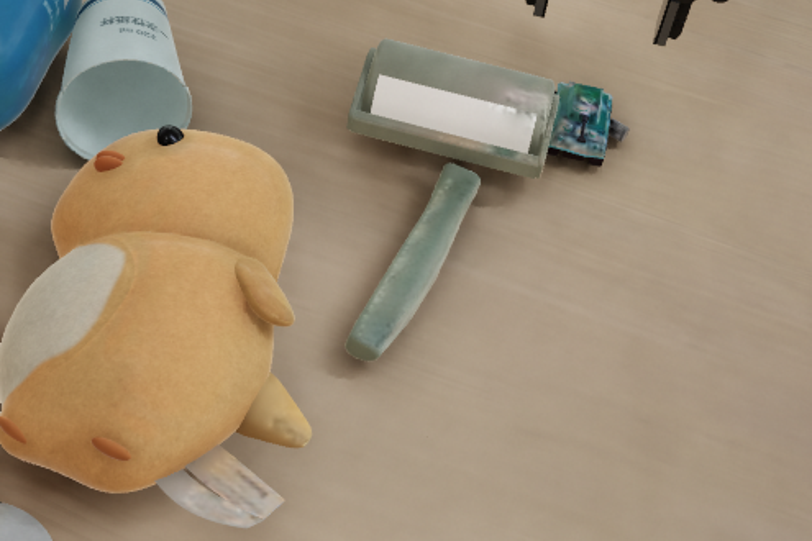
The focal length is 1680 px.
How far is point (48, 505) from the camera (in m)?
0.786
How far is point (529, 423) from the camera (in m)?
0.863
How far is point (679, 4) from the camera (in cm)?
93.6
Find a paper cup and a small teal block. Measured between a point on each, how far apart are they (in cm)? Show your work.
Paper cup: at (114, 25), depth ≈ 91.0 cm
Small teal block: at (586, 125), depth ≈ 97.9 cm
Gap across the image ≈ 26.4 cm
Depth gap = 97.9 − 91.0 = 6.9 cm
Straight-line distance = √(gap across the image² + depth gap²) = √(26.4² + 6.9²) = 27.3 cm
